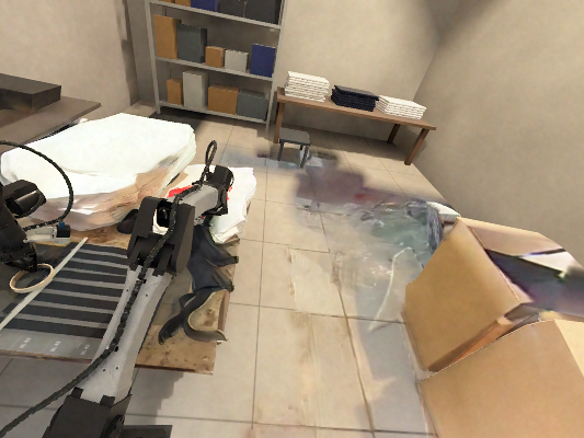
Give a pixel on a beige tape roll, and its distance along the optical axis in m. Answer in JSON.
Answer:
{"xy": [52, 269], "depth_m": 0.584}

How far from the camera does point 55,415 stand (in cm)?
30.8

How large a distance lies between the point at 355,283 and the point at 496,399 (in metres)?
0.661

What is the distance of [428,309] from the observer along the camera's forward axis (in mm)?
1115

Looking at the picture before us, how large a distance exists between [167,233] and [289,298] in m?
0.869

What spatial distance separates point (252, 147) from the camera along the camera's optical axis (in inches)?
92.85

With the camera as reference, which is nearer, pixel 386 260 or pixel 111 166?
pixel 111 166

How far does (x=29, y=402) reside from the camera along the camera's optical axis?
65.7cm

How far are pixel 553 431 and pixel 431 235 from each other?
0.802 m

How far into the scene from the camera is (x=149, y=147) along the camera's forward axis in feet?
3.114

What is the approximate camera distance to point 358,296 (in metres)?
1.274

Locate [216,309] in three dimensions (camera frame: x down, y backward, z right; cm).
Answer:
(24.6, -63.9, -21.2)

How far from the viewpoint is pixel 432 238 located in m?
1.292

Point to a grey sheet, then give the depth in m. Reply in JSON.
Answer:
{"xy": [15, 344], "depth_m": 0.457}

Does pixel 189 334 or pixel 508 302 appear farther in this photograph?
pixel 508 302

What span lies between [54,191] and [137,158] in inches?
11.09

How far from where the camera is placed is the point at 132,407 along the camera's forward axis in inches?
28.21

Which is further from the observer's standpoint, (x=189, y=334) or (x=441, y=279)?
(x=441, y=279)

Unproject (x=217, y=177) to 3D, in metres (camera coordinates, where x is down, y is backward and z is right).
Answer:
(-0.120, -0.682, -0.223)
